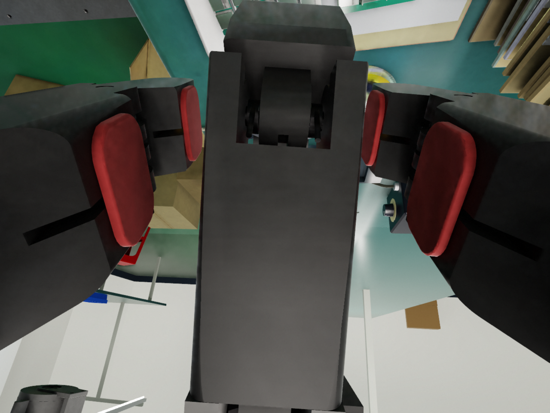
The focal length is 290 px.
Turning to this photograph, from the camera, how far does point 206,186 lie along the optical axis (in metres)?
0.072

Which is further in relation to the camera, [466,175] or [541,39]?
[541,39]

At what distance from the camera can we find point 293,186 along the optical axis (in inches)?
2.85

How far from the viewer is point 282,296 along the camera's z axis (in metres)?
0.073

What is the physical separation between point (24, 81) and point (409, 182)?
1.869m

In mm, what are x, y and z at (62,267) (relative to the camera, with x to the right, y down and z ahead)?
(-46, 13, 63)

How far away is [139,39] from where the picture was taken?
1170mm

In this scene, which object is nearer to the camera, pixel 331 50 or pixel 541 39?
pixel 331 50

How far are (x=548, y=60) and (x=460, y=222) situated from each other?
0.240 metres

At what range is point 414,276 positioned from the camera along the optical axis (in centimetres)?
140.3

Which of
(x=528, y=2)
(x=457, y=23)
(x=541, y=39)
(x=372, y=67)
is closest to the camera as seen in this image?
(x=541, y=39)

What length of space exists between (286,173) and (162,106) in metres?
0.078

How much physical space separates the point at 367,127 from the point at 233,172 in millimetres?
99

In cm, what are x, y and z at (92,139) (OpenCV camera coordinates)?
(-4.1, -1.5, 6.5)

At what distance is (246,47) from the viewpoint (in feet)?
0.272

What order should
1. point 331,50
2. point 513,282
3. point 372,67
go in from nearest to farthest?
point 513,282 → point 331,50 → point 372,67

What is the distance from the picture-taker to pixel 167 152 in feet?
0.429

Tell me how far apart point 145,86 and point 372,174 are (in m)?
0.468

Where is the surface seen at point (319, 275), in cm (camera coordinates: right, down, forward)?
(1.1, 1.7, 7.3)

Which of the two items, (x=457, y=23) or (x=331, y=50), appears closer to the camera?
(x=331, y=50)

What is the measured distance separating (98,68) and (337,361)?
5.361 ft

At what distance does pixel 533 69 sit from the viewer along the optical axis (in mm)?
227

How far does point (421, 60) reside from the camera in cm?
32.6
